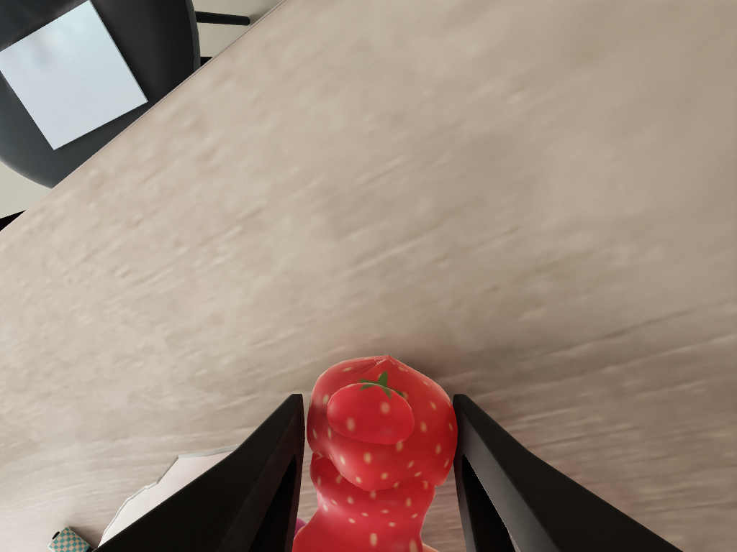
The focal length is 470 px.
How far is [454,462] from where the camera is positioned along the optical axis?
0.118 meters

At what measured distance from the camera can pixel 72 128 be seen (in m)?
0.481

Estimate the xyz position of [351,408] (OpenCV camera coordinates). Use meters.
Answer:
(-0.004, 0.028, 0.099)

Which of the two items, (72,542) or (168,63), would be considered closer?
(72,542)

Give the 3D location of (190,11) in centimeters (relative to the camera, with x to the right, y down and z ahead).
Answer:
(-16.5, -24.6, 43.5)

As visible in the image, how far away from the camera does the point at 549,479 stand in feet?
0.249

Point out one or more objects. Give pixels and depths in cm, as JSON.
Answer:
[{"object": "white paper", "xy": [68, 78], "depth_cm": 45.8}]

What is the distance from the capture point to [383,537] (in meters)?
0.113

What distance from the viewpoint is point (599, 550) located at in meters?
0.059

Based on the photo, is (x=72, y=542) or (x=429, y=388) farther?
(x=72, y=542)

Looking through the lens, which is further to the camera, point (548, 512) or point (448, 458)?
point (448, 458)

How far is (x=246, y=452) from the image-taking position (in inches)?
3.36

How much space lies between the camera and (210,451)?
0.472 ft

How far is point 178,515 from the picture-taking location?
66mm

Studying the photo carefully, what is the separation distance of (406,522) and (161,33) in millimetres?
461

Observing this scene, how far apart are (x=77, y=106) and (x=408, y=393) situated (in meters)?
0.510

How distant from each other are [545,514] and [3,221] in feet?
4.087

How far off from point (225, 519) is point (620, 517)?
2.17 inches
